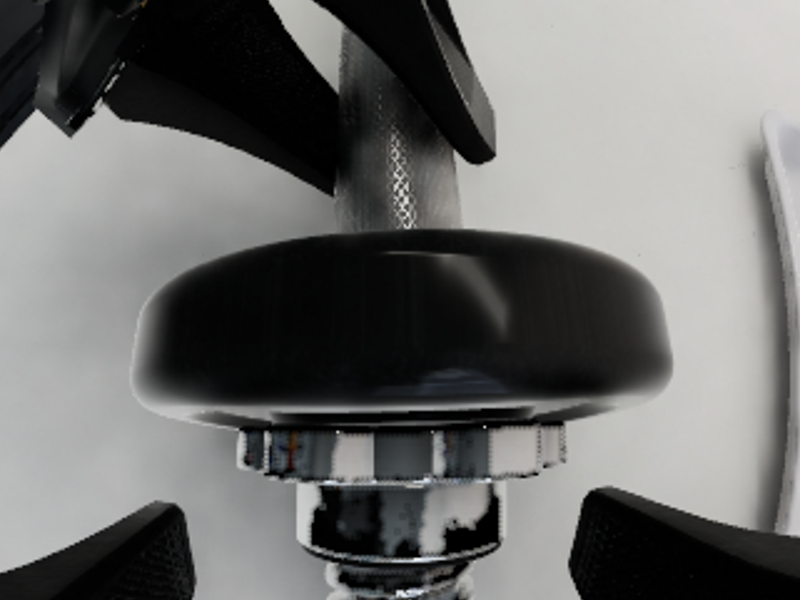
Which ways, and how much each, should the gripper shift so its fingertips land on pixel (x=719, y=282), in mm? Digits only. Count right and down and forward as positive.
139, -46, 64
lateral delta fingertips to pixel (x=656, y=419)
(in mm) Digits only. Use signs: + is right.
94
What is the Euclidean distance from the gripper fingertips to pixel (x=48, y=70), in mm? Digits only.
139
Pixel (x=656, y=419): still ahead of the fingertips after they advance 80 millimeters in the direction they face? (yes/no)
No
